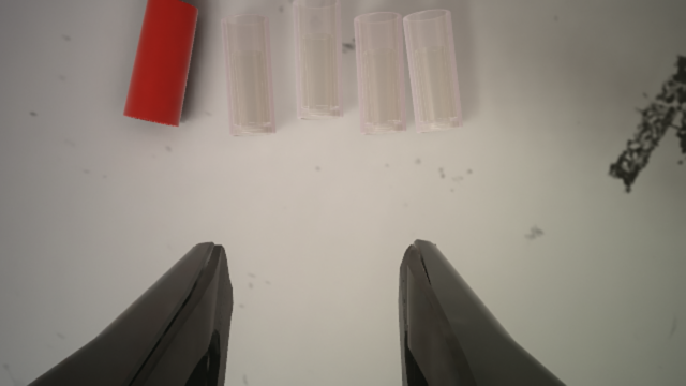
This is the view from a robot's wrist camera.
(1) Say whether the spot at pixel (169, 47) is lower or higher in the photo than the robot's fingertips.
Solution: Higher
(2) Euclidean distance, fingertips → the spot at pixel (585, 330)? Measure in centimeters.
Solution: 14.7 cm
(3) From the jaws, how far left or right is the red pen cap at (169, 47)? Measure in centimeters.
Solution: 4.8 cm to the left
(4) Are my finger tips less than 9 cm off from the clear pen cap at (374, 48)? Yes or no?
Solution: No
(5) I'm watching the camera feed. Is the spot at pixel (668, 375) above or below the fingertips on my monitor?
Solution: Below
